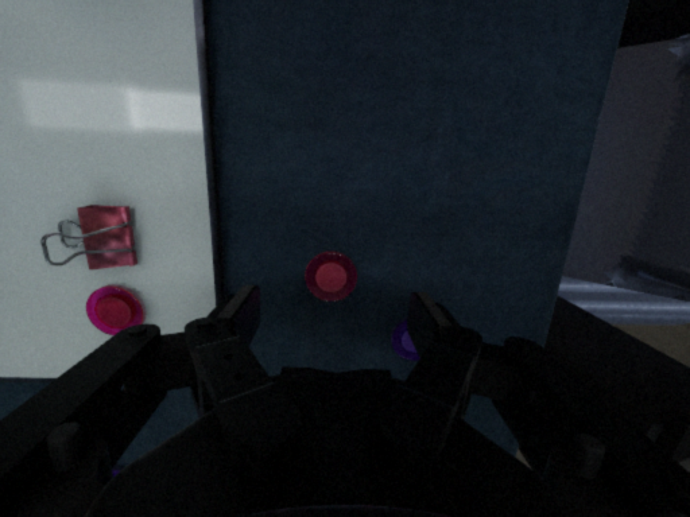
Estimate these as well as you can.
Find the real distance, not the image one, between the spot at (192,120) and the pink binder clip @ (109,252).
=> 8.1 cm.
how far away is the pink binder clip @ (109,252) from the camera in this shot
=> 15.9 cm.
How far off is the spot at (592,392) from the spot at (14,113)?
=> 25.9 cm.
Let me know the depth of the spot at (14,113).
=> 14.8 cm.
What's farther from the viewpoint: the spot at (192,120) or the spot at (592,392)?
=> The spot at (192,120).
